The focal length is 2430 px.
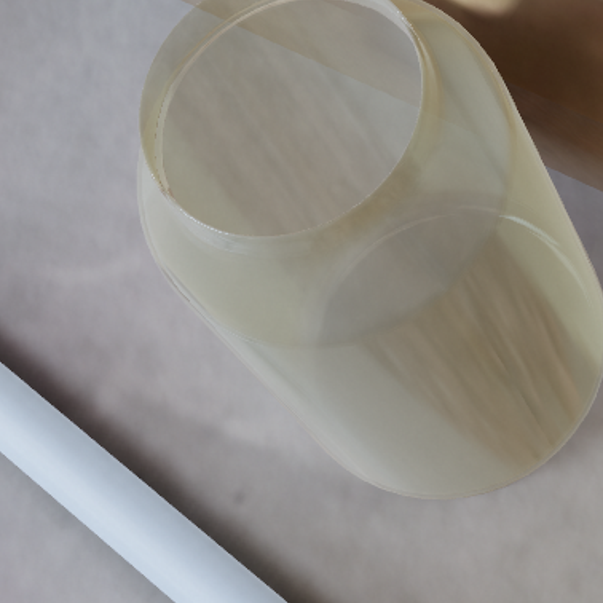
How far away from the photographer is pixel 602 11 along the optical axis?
875mm

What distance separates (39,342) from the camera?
985mm

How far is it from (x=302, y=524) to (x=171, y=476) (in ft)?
0.190

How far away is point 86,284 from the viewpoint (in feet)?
3.239

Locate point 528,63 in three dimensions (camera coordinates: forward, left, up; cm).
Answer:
(87.6, -8.2, 8.6)

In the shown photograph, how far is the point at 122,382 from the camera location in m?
0.968

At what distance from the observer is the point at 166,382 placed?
0.962 metres

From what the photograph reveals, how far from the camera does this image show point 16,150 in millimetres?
1019

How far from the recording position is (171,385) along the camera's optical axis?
0.961m

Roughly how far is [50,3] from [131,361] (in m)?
0.171

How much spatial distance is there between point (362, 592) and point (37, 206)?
0.221 m

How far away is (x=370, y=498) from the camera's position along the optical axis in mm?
922

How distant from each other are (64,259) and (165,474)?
0.106 m

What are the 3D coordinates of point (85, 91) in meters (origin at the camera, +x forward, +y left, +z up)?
(1.019, 0.091, 0.088)
